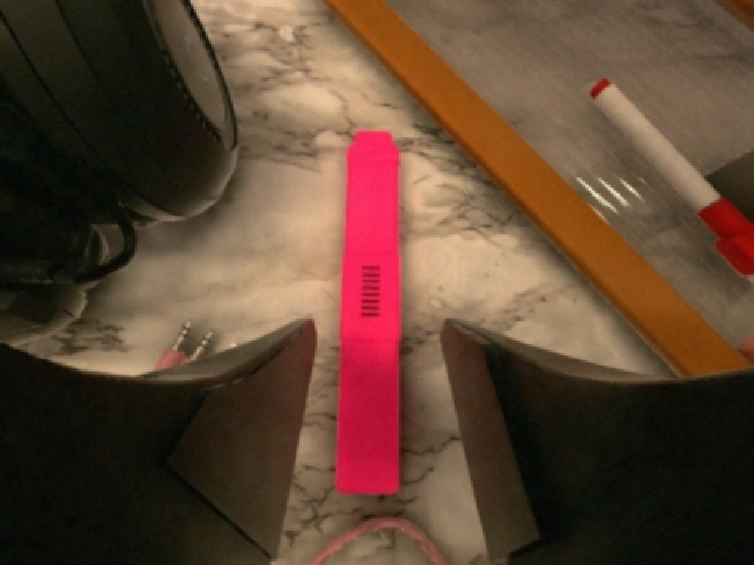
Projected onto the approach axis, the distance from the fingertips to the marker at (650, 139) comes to 0.073 m.
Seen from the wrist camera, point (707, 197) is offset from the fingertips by 0.136 m right.
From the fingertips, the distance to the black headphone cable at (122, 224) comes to 0.087 m.
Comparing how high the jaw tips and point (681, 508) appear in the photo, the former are higher.
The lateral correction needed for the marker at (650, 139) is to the right.
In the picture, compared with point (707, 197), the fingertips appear lower.
